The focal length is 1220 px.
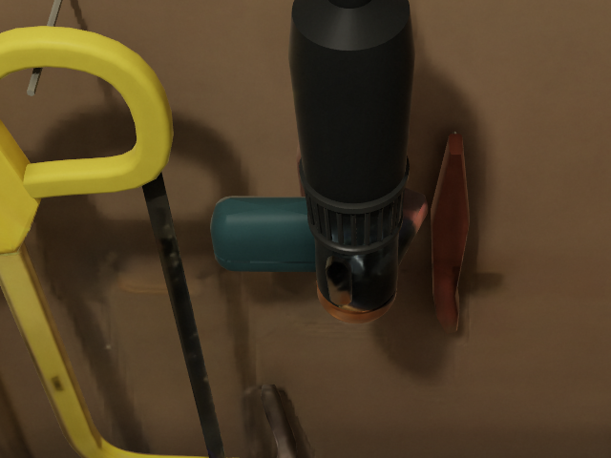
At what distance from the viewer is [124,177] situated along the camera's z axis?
0.639 metres

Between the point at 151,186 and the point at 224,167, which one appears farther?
the point at 224,167

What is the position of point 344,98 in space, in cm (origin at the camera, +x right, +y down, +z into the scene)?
(1.7, -5.7, 53.5)

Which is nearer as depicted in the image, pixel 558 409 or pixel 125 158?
pixel 125 158

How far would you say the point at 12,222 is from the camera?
2.208 feet

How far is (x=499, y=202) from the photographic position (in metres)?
0.796

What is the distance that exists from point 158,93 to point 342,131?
9.9 centimetres

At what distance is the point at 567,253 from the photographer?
83.7 centimetres

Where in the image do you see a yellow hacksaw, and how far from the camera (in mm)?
[154,155], 623 mm

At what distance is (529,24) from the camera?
0.673 m

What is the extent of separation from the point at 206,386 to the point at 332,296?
7.79 inches

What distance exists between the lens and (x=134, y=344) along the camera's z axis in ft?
3.017

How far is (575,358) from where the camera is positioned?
3.093 feet

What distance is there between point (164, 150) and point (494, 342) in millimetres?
396

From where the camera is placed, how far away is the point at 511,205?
798mm

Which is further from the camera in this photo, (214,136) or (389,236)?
(214,136)

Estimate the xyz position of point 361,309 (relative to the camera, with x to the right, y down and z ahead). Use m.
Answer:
(0.031, 0.045, 0.675)

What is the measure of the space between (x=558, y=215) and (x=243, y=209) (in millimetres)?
238
